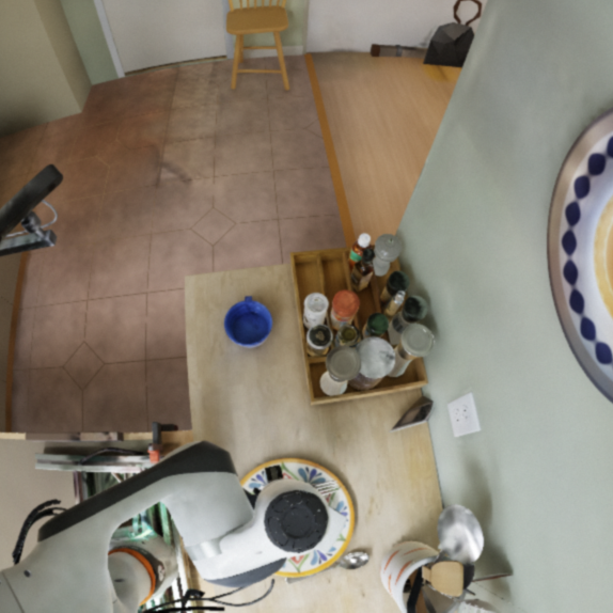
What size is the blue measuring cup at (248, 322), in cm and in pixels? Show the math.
Physical size ≈ 11.1 cm
Endpoints: (231, 340), (265, 306)
Size in the image = √((265 − 231)² + (340 − 306)²) = 48 px
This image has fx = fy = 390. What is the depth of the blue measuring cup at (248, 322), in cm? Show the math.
Depth = focal length × physical size / size in the image = 390 × 11.1 / 48 = 90.2 cm
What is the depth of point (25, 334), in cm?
173.2
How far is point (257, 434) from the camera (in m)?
0.824
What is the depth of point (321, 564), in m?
0.709
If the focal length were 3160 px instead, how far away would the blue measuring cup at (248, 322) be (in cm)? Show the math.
Depth = focal length × physical size / size in the image = 3160 × 11.1 / 48 = 730.8 cm
